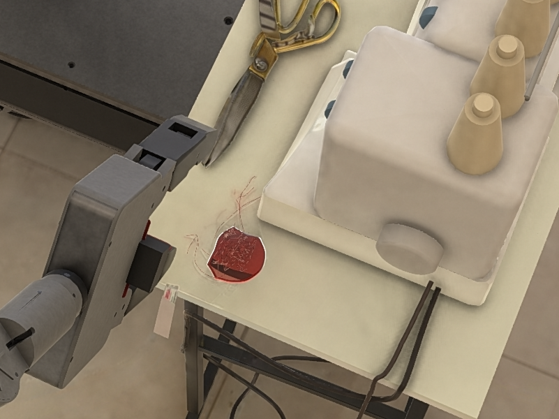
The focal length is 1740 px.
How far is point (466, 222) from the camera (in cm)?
158.8
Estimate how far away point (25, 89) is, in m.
2.351
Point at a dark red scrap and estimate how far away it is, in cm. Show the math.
Position in the image: (232, 257)
Endpoints: (214, 248), (262, 268)
Size in the image = √((262 − 214)² + (268 − 248)²) = 52 px
True size ≈ 5.3 cm
Distance from the camera = focal length × true size ÷ size in the image = 1740 × 5.3 ÷ 52 = 177.3 cm
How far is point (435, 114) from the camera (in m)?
1.555
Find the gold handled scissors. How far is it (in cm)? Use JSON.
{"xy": [252, 82], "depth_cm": 185.6}
